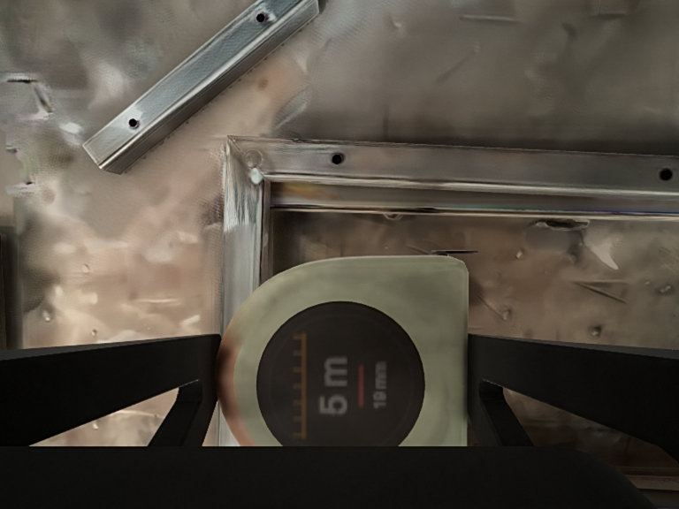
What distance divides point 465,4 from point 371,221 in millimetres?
114

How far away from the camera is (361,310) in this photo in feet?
0.277

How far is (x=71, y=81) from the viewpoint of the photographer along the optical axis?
175 millimetres

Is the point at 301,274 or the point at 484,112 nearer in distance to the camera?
the point at 301,274

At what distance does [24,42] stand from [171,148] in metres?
0.090

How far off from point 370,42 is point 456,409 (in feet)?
0.545

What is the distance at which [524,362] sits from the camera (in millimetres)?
63

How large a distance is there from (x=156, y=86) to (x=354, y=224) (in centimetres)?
11.1

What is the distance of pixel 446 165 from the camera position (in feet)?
0.446

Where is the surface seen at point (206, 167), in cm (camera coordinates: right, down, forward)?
(-6.7, -4.4, 17.5)

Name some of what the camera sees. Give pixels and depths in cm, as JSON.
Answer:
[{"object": "loose steel tube", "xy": [138, 119], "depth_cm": 15.9}]

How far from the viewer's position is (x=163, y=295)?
0.179m

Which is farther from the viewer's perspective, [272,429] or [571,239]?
[571,239]

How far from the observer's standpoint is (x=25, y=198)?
178 mm

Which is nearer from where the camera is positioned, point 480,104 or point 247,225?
point 247,225

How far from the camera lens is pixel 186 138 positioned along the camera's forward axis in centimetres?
17.5

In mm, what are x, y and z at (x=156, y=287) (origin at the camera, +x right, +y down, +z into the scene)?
(-94, 17, 179)

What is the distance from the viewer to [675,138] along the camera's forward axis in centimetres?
17.1
